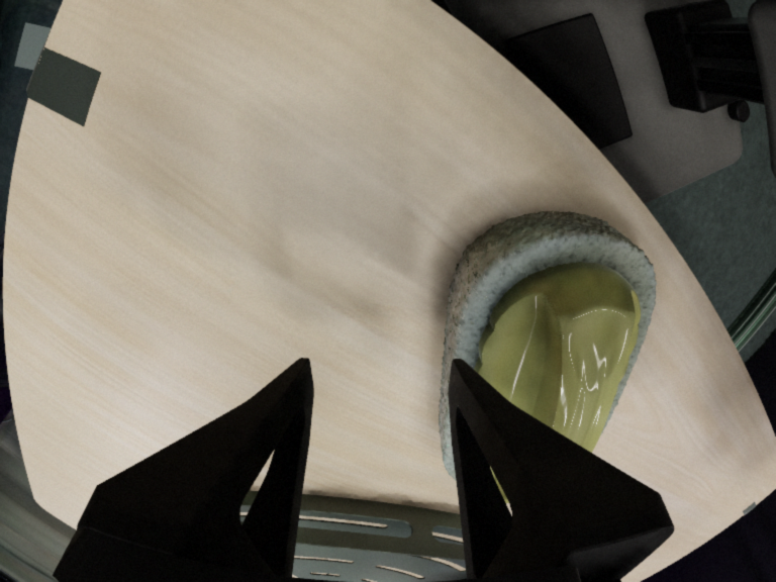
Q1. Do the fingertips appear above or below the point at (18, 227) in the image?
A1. below

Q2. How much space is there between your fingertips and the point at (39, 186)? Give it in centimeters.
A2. 16.7

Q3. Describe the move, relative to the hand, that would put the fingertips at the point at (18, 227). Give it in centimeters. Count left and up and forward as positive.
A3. (17.7, 4.3, 3.7)

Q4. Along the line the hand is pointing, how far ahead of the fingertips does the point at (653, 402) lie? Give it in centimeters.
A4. 3.7

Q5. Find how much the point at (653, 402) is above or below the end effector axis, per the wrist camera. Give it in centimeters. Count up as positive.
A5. -6.5

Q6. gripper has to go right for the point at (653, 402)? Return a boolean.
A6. true

